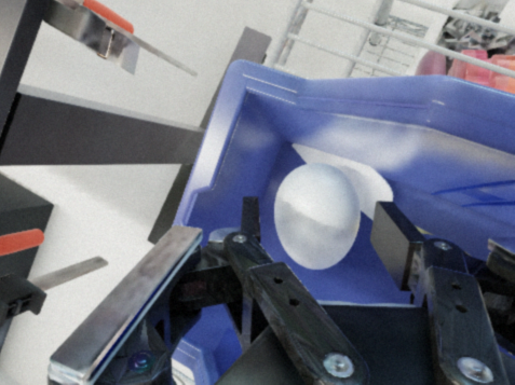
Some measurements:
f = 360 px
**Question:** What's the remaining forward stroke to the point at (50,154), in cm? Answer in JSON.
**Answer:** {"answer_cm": 24.6}

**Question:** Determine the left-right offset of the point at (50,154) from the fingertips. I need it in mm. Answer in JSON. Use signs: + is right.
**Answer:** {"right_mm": -270}

